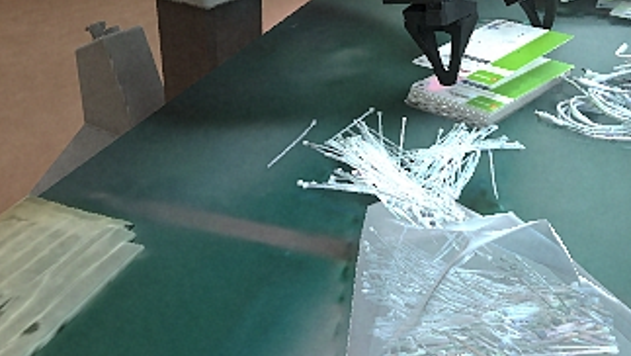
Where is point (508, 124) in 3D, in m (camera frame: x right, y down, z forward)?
(0.200, -0.058, 0.746)

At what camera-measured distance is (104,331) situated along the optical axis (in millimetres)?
480

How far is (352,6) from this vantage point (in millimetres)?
1123

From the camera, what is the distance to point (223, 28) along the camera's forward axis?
1.028 metres

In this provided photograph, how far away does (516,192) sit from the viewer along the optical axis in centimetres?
62.8

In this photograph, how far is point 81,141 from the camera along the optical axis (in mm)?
1311

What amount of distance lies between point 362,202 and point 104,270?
0.705 ft

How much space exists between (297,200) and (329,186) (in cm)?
3.0

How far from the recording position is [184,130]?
28.97 inches

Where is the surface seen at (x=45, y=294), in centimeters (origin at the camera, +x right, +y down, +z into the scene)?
(-18.4, 7.7, 50.5)

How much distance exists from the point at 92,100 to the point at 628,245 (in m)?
0.988

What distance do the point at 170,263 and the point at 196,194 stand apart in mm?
97

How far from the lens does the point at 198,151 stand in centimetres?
69.5

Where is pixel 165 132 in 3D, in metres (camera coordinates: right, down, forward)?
(-0.153, -0.049, 0.732)

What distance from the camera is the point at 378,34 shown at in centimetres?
100.3

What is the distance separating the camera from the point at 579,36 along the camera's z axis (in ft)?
3.256
